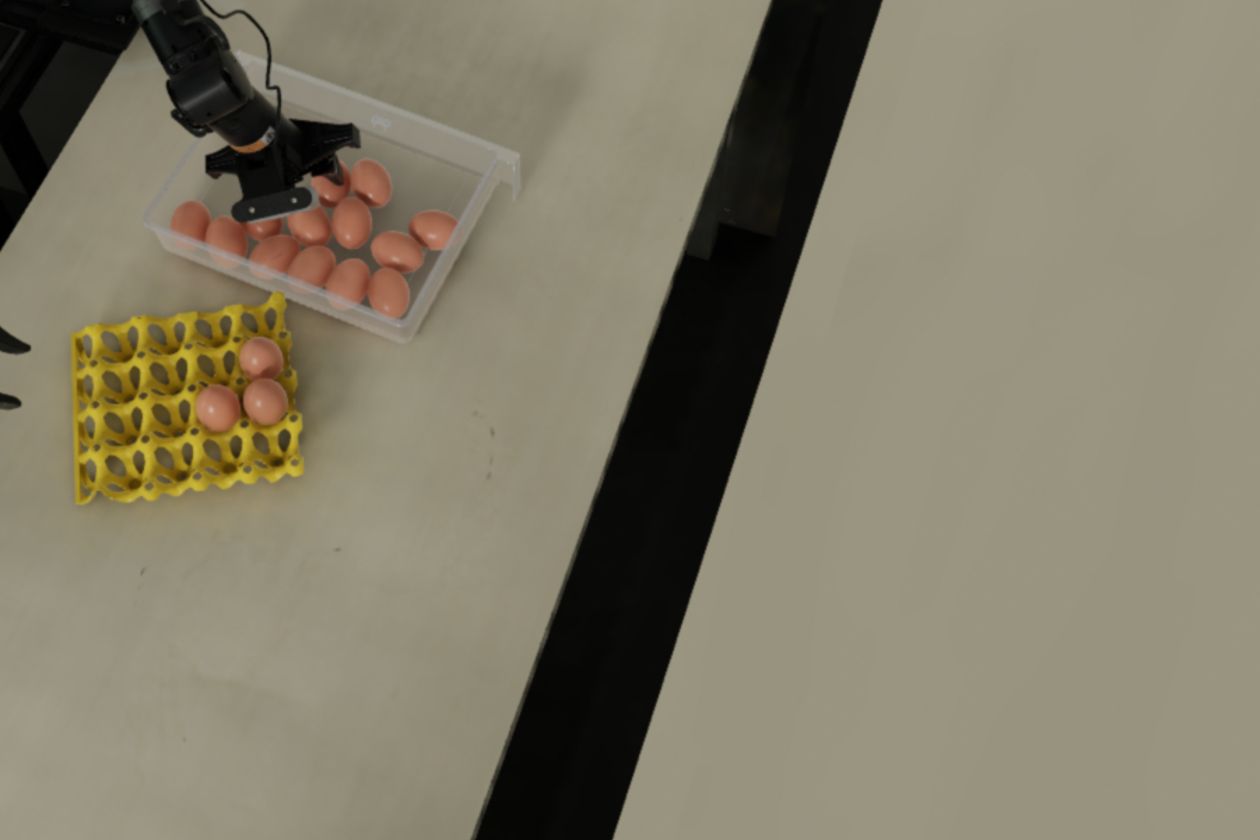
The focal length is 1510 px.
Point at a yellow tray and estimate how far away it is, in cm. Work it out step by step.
Pixel: (216, 354)
Endpoints: (72, 417), (297, 383)
Span in pixels = √((297 − 72)² + (417 − 383)²) = 228 px
Real span ≈ 22.5 cm
Depth = focal length × real span / span in pixels = 1510 × 22.5 / 228 = 149.0 cm
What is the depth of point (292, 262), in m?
1.587
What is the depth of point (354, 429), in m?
1.539
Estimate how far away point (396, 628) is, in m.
1.440
